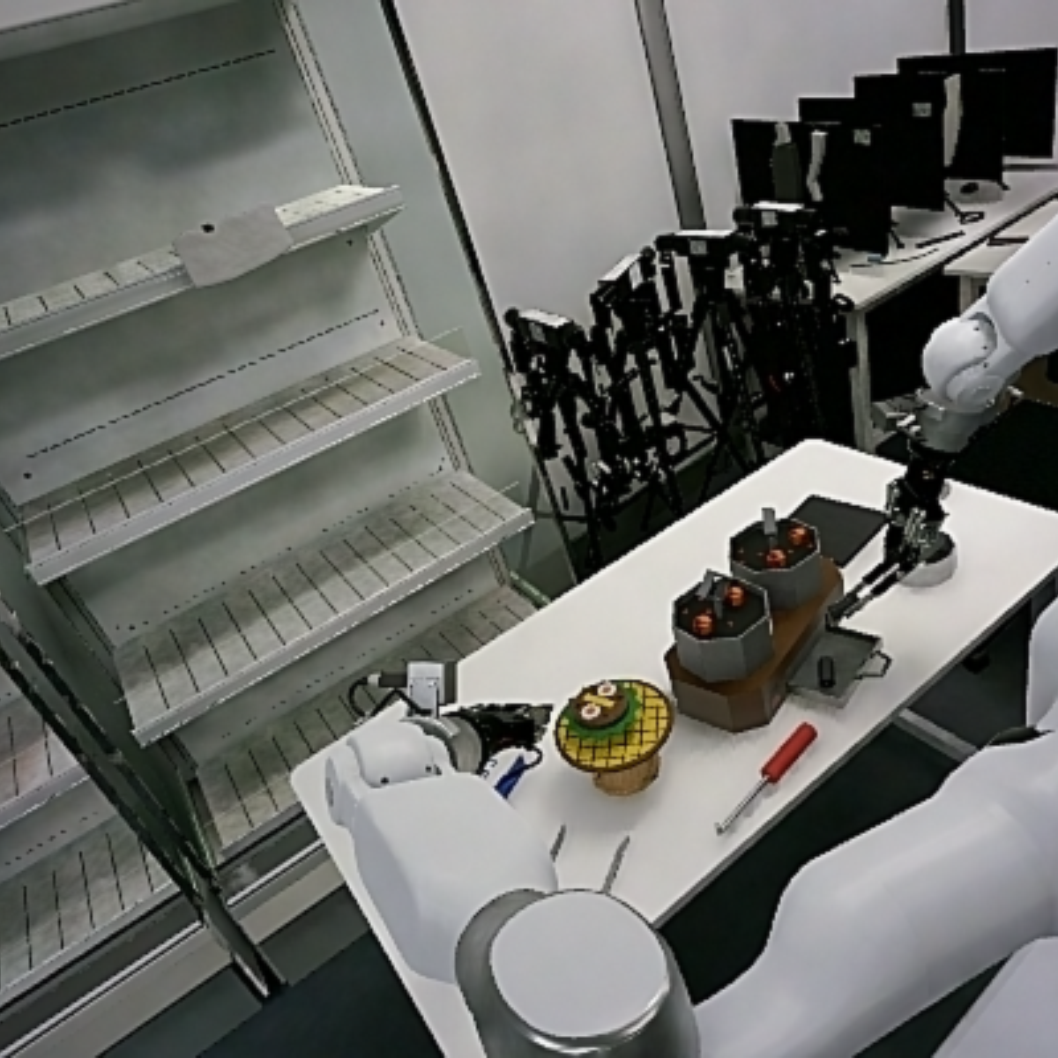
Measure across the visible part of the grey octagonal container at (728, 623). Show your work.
True span ≈ 13.5 cm
Edges: (672, 629), (769, 620)
Span in the image = √((769 - 672)² + (629 - 620)²) = 97 px
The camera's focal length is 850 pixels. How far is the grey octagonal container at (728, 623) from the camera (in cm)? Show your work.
Distance = focal length · true span / span in the image = 850 · 13.5 / 97 = 118.3 cm
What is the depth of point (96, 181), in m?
1.595
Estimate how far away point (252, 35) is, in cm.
166.4
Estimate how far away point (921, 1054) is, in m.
1.436
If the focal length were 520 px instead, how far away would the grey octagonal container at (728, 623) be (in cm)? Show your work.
Distance = focal length · true span / span in the image = 520 · 13.5 / 97 = 72.4 cm
